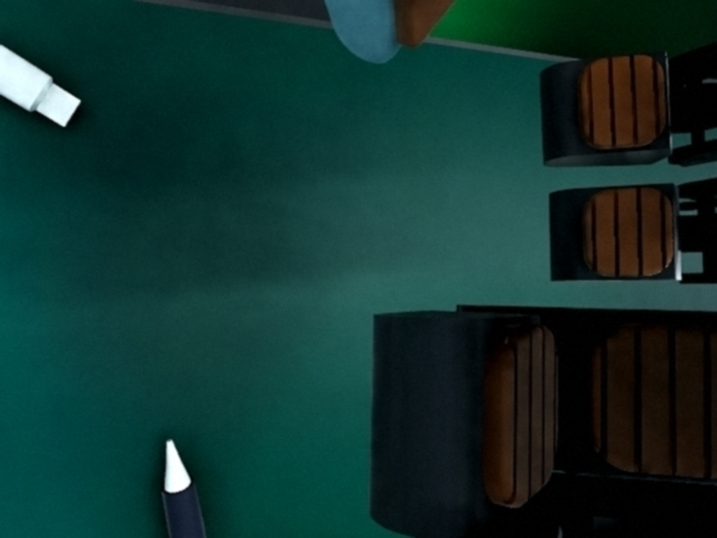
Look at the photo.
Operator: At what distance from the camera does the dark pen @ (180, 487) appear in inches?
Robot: 6.4 in
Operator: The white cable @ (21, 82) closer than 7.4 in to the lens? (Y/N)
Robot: Y
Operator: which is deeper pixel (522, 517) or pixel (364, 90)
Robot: Pixel (364, 90)
